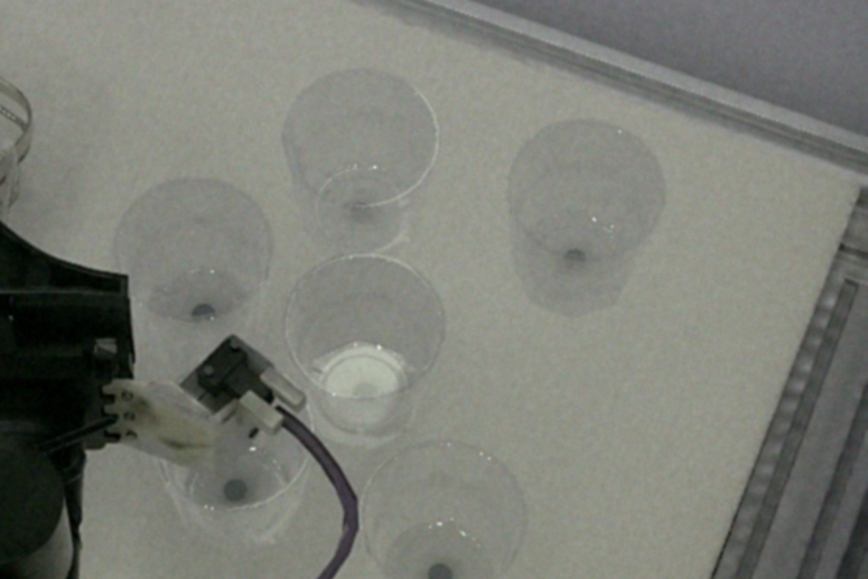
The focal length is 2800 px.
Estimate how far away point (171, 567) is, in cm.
146.6
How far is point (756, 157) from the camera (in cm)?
156.0
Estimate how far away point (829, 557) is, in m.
1.47
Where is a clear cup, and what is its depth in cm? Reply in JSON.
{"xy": [448, 561], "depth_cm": 145.4}
